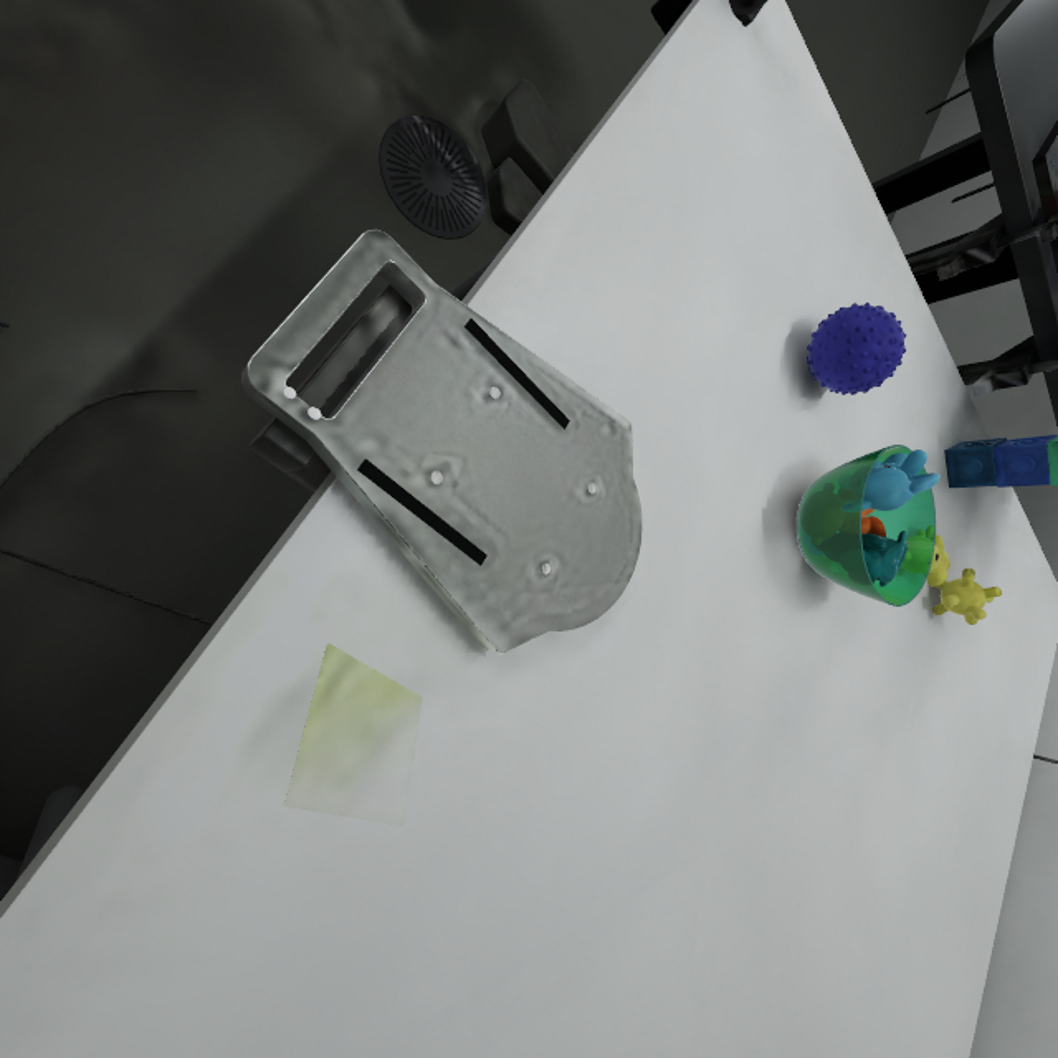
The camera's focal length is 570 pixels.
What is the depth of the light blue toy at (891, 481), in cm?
52.5
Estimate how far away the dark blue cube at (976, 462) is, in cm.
76.8
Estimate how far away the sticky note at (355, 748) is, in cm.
32.1
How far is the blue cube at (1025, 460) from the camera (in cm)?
74.0
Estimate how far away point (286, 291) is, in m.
1.003
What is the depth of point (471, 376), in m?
0.350
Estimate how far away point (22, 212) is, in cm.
80.7
